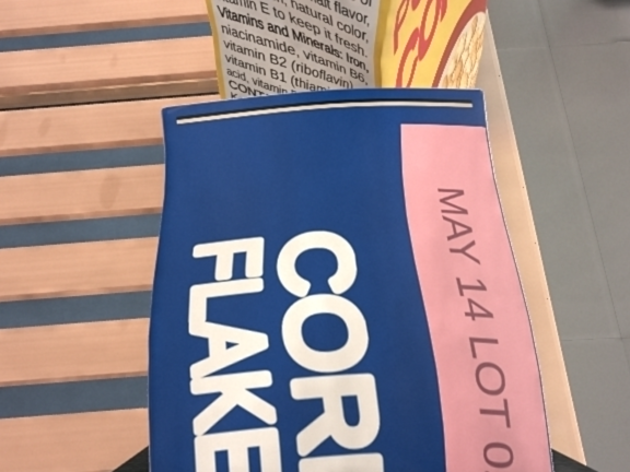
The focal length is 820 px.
Estimate the distance from the camera to the spot at pixel (305, 449). (Unit: metres) Answer in JSON.
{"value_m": 0.072}
distance from camera to the spot at pixel (448, 15)? (Unit: metres) Answer in JSON.
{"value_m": 0.189}
Could you estimate how far the spot at pixel (249, 69) is from the camera? (Unit: metres) Answer in JSON.
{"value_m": 0.164}
Need the farther of the spot at pixel (336, 105) and the spot at pixel (130, 243) from the camera. Answer in JSON.
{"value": "spot at pixel (130, 243)"}
How far is the spot at pixel (178, 356) from where the picture was taken? (Unit: metres) Answer in JSON.
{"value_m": 0.078}
